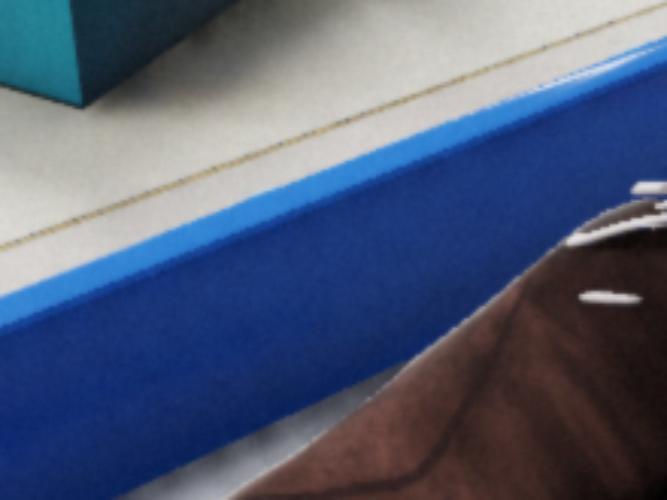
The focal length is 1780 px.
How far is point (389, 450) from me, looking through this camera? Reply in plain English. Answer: Roughly 292mm.
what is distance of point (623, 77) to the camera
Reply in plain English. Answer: It's roughly 414mm from the lens.
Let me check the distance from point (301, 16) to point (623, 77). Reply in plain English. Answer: About 192mm, straight-line.
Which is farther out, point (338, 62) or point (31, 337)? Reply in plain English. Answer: Point (338, 62), by depth.
